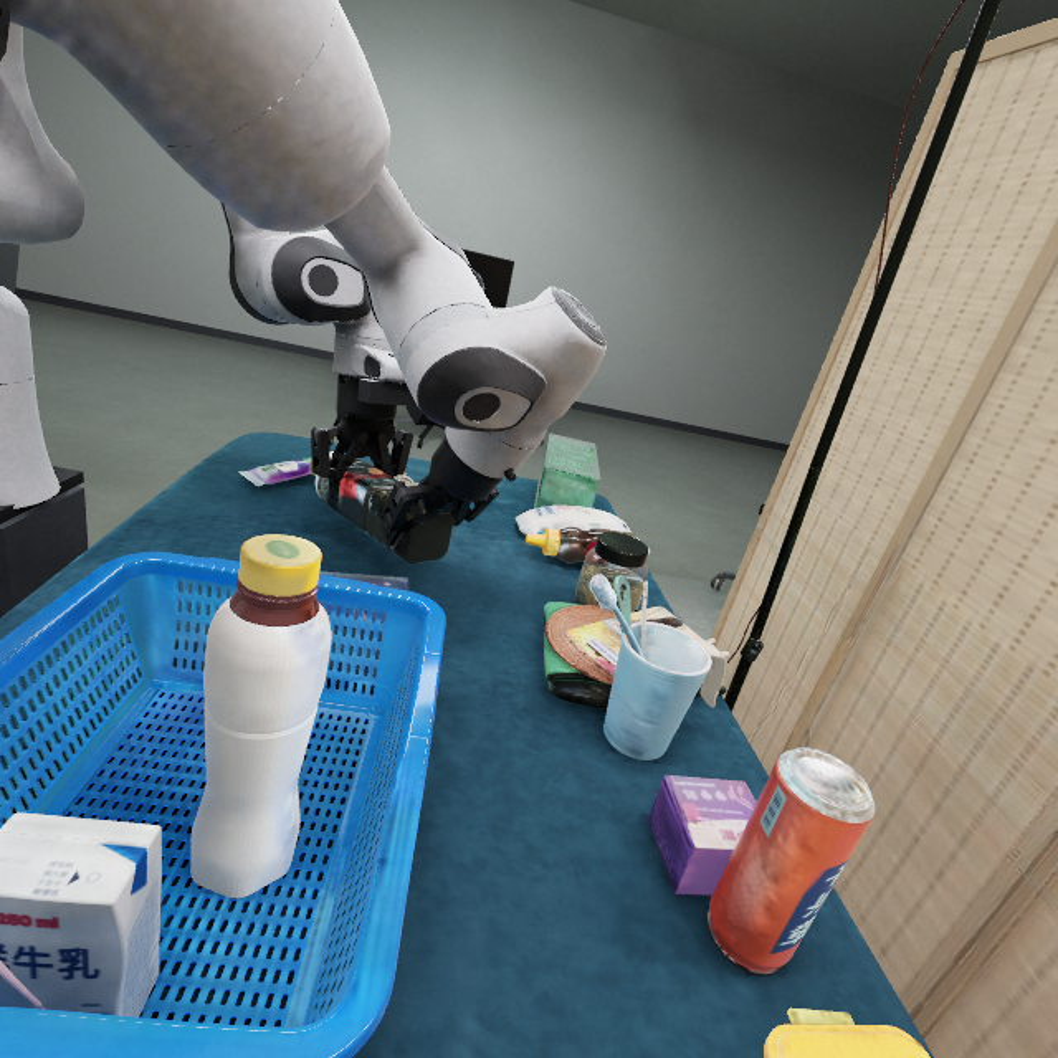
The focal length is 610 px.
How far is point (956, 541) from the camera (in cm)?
109.9
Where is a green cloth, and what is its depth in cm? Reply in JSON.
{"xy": [566, 678], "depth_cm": 60.9}
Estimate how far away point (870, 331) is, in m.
0.883
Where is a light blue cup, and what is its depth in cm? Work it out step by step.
Pixel: (633, 718)
Opposite edges: (647, 760), (679, 630)
Apparent span = √((679 − 647)² + (760 − 630)²) = 134 px
Actual span ≈ 12.1 cm
Depth = focal length × actual span / apparent span = 610 × 12.1 / 134 = 55.1 cm
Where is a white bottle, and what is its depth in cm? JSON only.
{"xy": [253, 714], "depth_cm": 31.8}
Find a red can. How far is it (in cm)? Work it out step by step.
Pixel: (754, 901)
Opposite edges: (736, 966), (839, 759)
Apparent span = √((839 − 736)² + (966 − 759)²) = 231 px
Actual span ≈ 15.2 cm
Depth = focal length × actual span / apparent span = 610 × 15.2 / 231 = 40.1 cm
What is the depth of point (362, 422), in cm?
77.7
